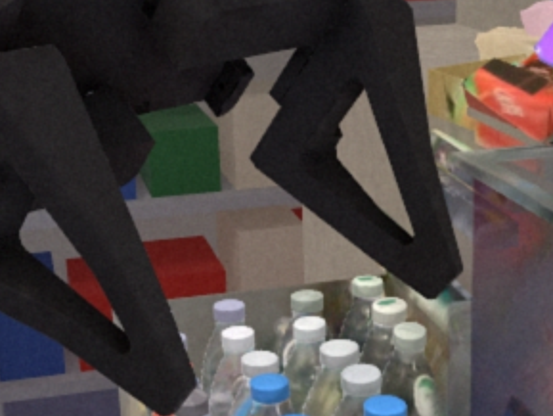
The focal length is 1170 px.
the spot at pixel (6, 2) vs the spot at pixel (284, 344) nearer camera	the spot at pixel (6, 2)
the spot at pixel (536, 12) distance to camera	1.160m
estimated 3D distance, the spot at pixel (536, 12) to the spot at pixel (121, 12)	0.925m
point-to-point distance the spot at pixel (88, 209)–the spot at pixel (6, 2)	0.051m
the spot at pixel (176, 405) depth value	0.246m
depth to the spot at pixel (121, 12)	0.295m
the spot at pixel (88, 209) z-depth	0.238m
